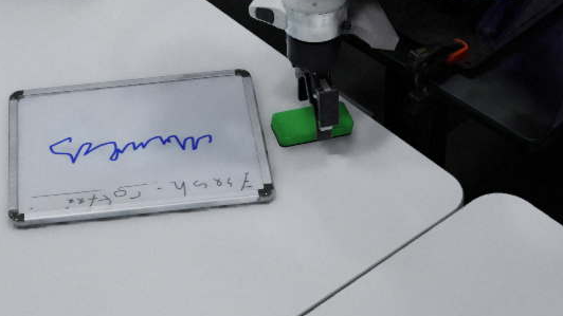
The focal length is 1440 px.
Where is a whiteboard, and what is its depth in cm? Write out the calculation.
Location: (116, 168)
Endpoints: (8, 159), (263, 133)
Size in the image = sqrt((263 - 8)^2 + (159 - 133)^2) = 256 px
Actual size ≈ 35.9 cm
Depth = focal length * actual size / size in the image = 1440 * 35.9 / 256 = 201.9 cm
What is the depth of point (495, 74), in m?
2.075
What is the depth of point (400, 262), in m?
1.845
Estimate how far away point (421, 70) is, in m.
2.047
